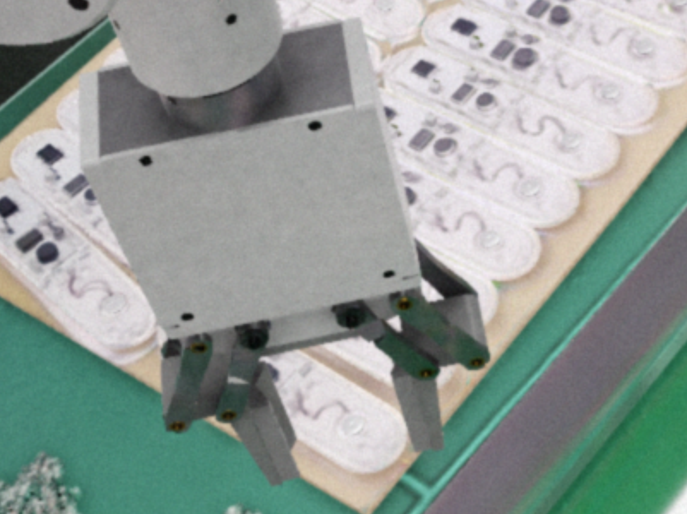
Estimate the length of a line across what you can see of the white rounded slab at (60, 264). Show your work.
True size ≈ 3.7 cm
Opposite edges: (39, 289), (88, 234)
Size in the image = √((88 - 39)² + (289 - 234)²) = 74 px
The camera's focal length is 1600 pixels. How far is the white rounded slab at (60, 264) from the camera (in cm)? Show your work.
Depth = focal length · true size / size in the image = 1600 · 3.7 / 74 = 80.0 cm
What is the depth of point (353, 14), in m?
0.897
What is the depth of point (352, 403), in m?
0.735
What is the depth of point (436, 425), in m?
0.636
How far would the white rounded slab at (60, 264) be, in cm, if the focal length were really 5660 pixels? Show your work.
Depth = focal length · true size / size in the image = 5660 · 3.7 / 74 = 283.0 cm
